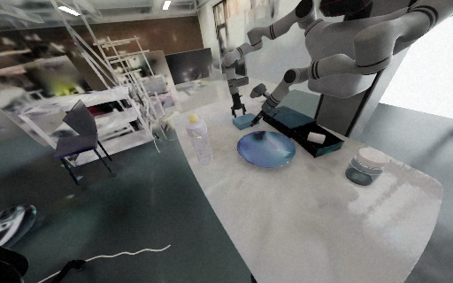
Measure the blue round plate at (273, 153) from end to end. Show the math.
Actual size ≈ 25.2 cm
Edges: (237, 149), (295, 149)
Apparent size = 295 - 237 = 58 px
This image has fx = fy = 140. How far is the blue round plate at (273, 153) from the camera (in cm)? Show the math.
Distance = focal length × actual size / apparent size = 140 × 25.2 / 58 = 60.8 cm
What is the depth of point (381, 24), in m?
0.32
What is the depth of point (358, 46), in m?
0.34
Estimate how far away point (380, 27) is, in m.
0.31
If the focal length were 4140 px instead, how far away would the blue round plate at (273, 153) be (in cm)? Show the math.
Distance = focal length × actual size / apparent size = 4140 × 25.2 / 58 = 1798.8 cm
